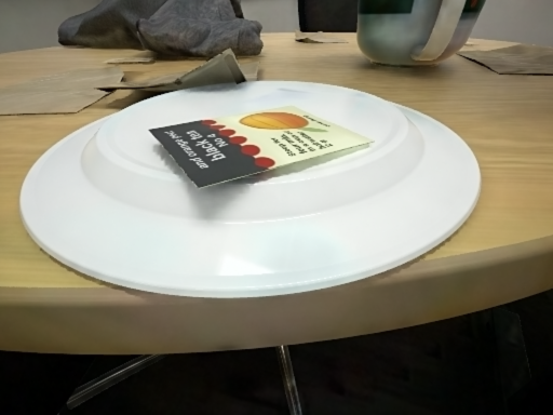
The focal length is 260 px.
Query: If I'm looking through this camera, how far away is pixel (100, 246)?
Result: 6.6 centimetres
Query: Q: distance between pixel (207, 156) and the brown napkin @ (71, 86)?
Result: 23.2 centimetres
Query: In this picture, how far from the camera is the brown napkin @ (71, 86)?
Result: 22.6 centimetres
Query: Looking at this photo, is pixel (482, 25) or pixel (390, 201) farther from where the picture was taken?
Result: pixel (482, 25)
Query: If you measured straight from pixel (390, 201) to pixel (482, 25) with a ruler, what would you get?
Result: 162.1 centimetres
